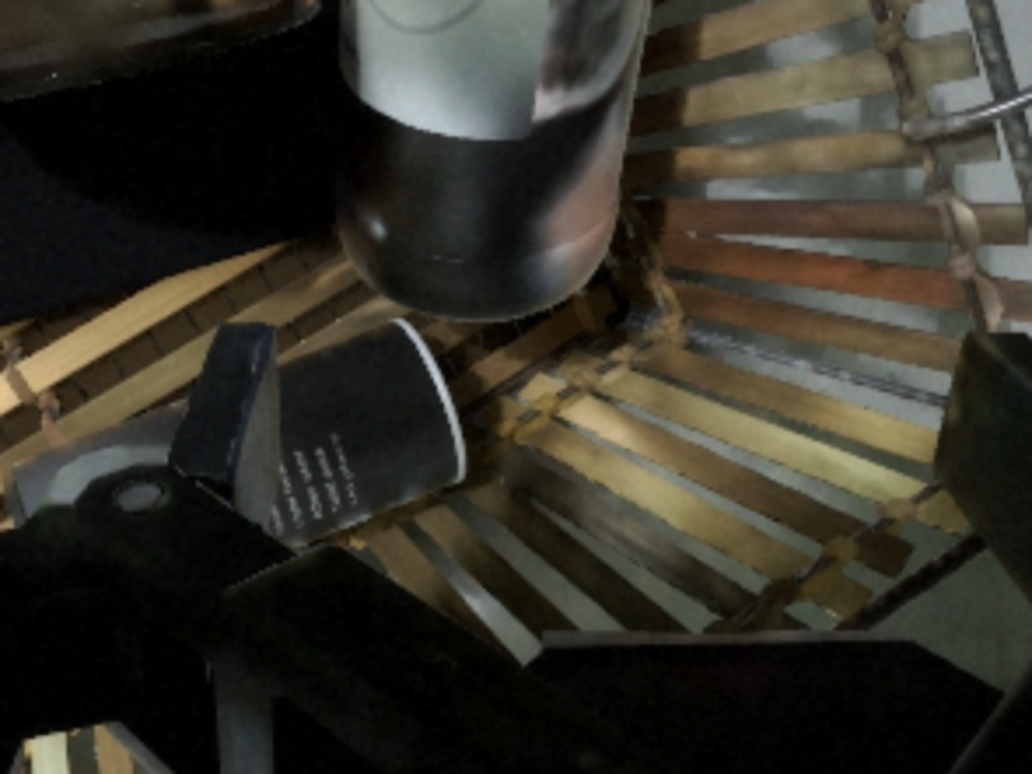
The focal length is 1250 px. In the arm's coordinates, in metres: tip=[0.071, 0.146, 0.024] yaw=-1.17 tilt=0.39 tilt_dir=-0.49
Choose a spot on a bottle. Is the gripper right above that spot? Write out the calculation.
Bottle: pixel (467, 103)
Going straight down, the gripper lands at: (426, 263)
Error right in the picture ≈ 0.001 m
Error up in the picture ≈ 0.030 m
Picture right, in the arm's axes = (cos(yaw), sin(yaw)) = (cos(-1.17), sin(-1.17)) = (0.390, -0.921)
Picture up, in the arm's axes = (-sin(yaw), cos(yaw)) = (0.921, 0.390)
Move = error right × picture right + error up × picture up = 0.001 × (0.390, -0.921) + 0.030 × (0.921, 0.390) = (0.028, 0.011) m
Goal = tip + move = (0.071, 0.146) + (0.028, 0.011) = (0.099, 0.157) m
Length of the move = √(0.028² + 0.011²) = 0.030 m
Lined up (within 0.02 m)? 0.030 ≥ 0.02, so no
